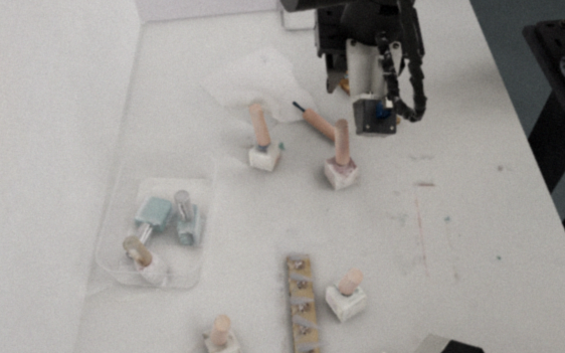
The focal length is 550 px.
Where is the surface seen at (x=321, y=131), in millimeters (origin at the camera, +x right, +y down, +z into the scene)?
(46, -56, 679)

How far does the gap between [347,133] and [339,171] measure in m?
0.06

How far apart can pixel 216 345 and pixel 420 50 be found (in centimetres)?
33.3

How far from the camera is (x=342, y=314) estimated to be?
530mm

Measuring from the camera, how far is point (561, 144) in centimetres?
77.8

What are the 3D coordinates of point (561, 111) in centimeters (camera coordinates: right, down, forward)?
(35.4, -8.5, 73.7)

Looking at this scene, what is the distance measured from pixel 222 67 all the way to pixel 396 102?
1.176 ft

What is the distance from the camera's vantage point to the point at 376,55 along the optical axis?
20.15 inches

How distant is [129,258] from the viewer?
1.918 ft

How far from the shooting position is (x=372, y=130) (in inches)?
19.16

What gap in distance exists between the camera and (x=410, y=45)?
36.1cm

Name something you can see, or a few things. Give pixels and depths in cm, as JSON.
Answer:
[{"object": "wooden strip", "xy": [297, 278], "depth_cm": 53.8}, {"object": "white paper tissue", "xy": [278, 92], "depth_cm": 72.9}, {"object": "light blue bottle", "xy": [163, 210], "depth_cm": 59.7}]

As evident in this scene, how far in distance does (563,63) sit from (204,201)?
465mm

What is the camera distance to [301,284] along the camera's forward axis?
55.3 centimetres

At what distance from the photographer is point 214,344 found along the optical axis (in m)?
0.50
